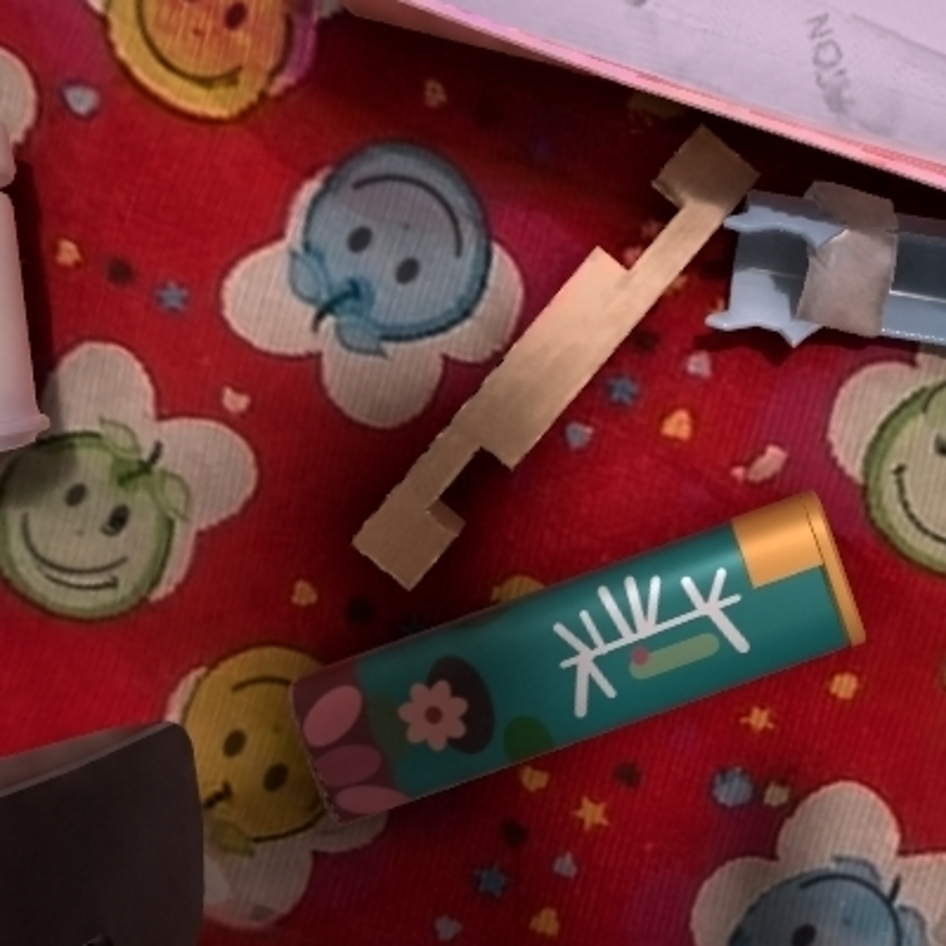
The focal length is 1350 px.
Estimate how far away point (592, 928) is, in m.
0.20
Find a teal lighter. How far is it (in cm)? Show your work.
Location: (798, 590)
Edges: (307, 758), (841, 564)
Size in pixels = sqrt((841 - 307)^2 + (758 - 564)^2) = 568 px
Real size ≈ 7.9 cm
Distance from the camera = focal length * real size / size in pixels = 1350 * 7.9 / 568 = 18.8 cm
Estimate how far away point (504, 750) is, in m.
0.19
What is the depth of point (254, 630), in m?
0.20
